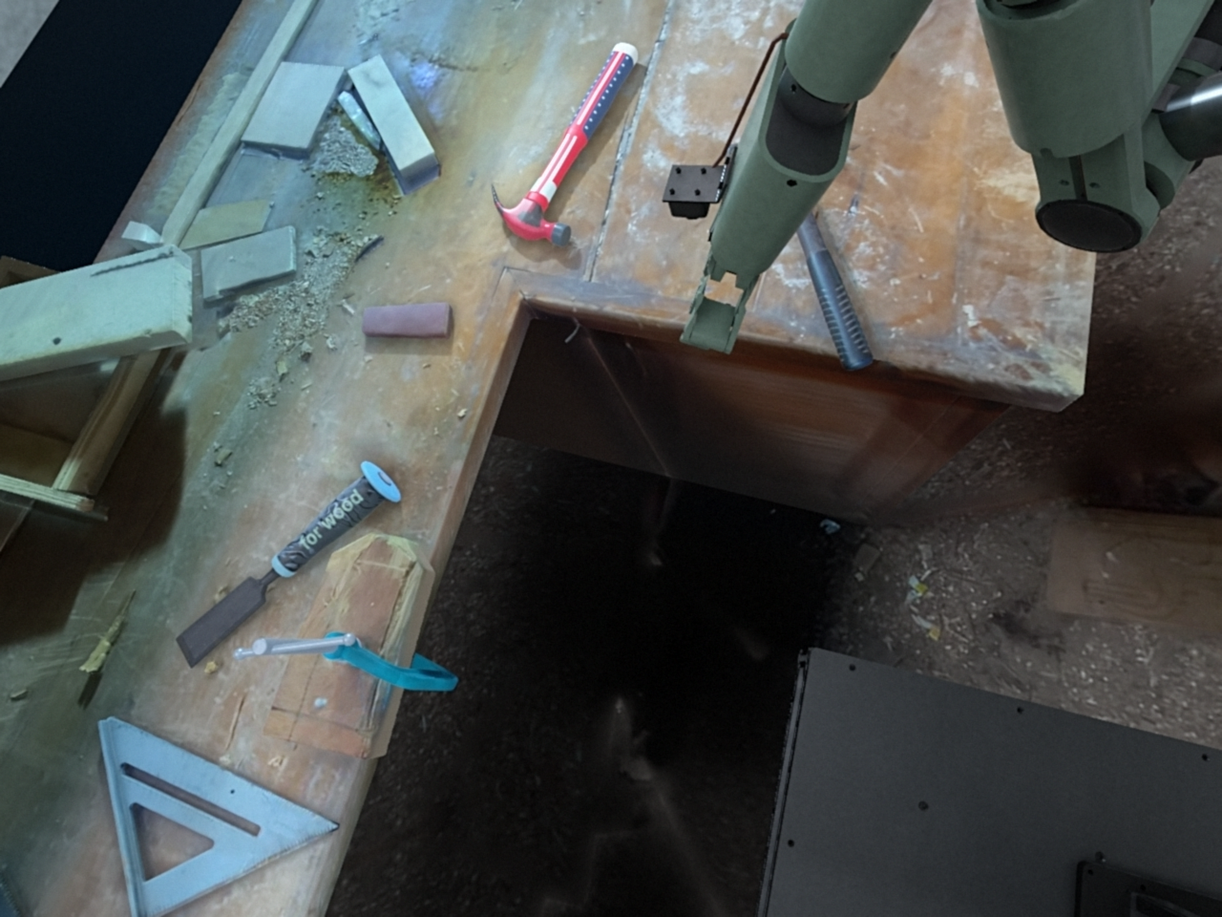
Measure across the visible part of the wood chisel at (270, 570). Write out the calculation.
Real size ≈ 27.0 cm
Edge pixels: (178, 645), (387, 476)
Size in pixels = √((387 - 178)² + (645 - 476)²) = 269 px
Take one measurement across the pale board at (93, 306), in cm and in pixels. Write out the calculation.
Real size ≈ 9.9 cm
Edge pixels: (85, 267), (104, 360)
Size in pixels = √((104 - 85)² + (360 - 267)²) = 95 px
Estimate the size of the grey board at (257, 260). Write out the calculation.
Real size ≈ 11.7 cm
Edge pixels: (202, 276), (295, 250)
Size in pixels = √((295 - 202)² + (276 - 250)²) = 97 px
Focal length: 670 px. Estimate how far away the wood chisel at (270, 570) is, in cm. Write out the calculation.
Depth = focal length · real size / size in pixels = 670 · 27.0 / 269 = 67.2 cm
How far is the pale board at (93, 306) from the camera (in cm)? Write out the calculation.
Depth = focal length · real size / size in pixels = 670 · 9.9 / 95 = 69.8 cm
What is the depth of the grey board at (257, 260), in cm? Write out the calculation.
Depth = focal length · real size / size in pixels = 670 · 11.7 / 97 = 80.8 cm
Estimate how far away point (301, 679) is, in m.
0.603
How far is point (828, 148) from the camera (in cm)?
32.1
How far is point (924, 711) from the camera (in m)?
0.948
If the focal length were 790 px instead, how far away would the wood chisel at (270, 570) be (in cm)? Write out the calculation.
Depth = focal length · real size / size in pixels = 790 · 27.0 / 269 = 79.3 cm
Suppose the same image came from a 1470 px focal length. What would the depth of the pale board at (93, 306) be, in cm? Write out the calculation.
Depth = focal length · real size / size in pixels = 1470 · 9.9 / 95 = 153.2 cm
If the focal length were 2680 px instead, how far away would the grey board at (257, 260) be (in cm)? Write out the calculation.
Depth = focal length · real size / size in pixels = 2680 · 11.7 / 97 = 323.3 cm
